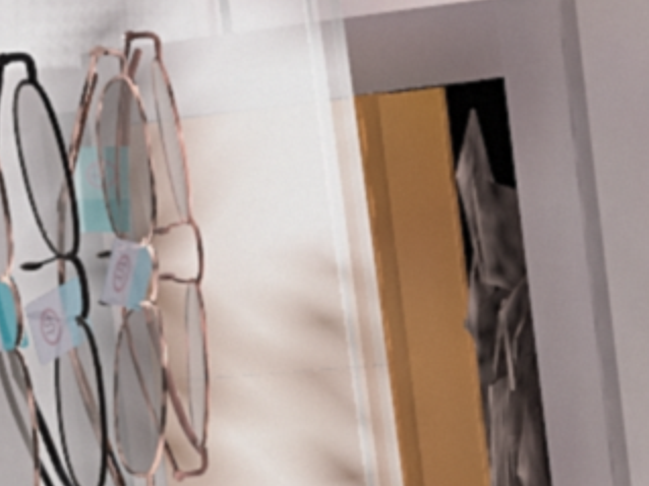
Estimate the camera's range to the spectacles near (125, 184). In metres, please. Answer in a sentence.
The spectacles near (125, 184) appear at a camera distance of 0.70 m.
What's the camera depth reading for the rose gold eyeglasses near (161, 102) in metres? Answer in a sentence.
Along the camera's viewing axis, the rose gold eyeglasses near (161, 102) are 0.74 m out.
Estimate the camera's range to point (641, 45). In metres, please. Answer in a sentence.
From where the picture was taken, point (641, 45) is about 2.36 m away.
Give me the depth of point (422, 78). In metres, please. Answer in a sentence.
The depth at point (422, 78) is 2.44 m.
